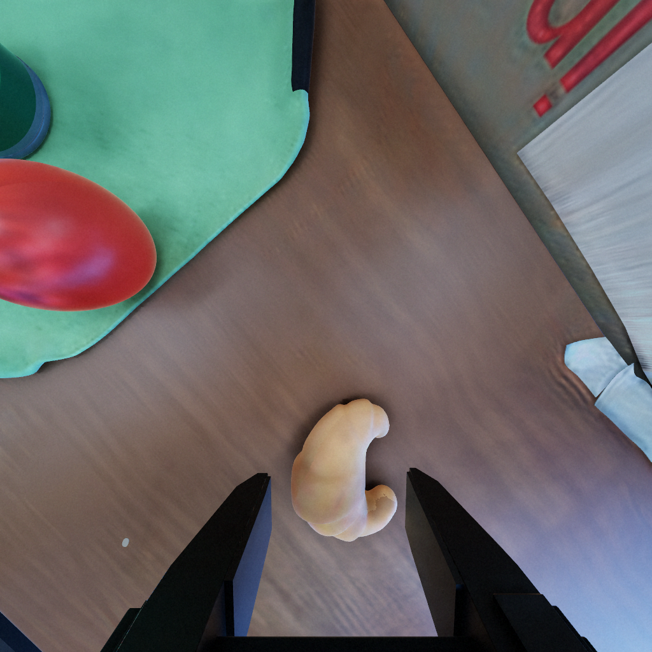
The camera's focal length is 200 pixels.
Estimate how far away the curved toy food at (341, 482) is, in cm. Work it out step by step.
True size ≈ 5.7 cm
Opposite edges: (334, 406), (348, 541)
Size in the image = √((348 − 334)² + (541 − 406)²) = 136 px
Distance from the camera = focal length × true size / size in the image = 200 × 5.7 / 136 = 8.4 cm
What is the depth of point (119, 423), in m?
0.098
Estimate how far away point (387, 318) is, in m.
0.098
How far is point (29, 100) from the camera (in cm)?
7.9
